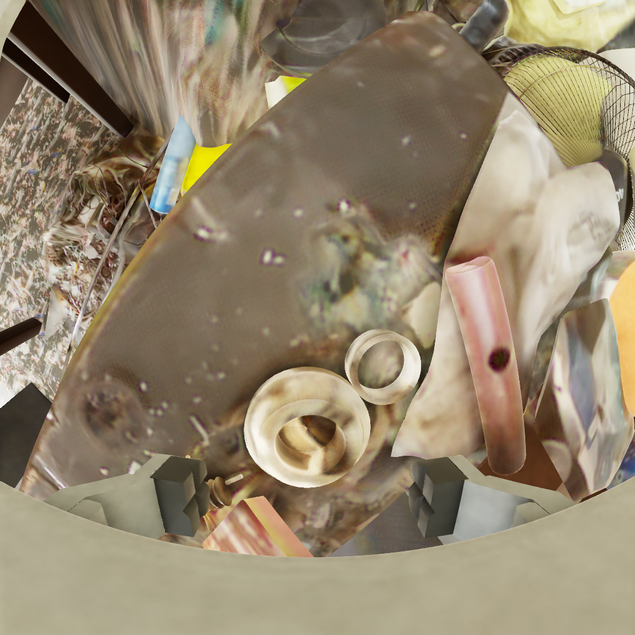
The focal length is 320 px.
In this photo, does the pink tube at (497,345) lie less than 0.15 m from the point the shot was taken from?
Yes

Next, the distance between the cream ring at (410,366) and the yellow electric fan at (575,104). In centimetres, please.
About 42.2 cm

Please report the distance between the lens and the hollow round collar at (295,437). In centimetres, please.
About 12.3 cm

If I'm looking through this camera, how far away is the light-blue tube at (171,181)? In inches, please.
About 15.7 in

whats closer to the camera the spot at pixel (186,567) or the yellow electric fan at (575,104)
The spot at pixel (186,567)

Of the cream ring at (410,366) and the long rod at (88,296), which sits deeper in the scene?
The long rod

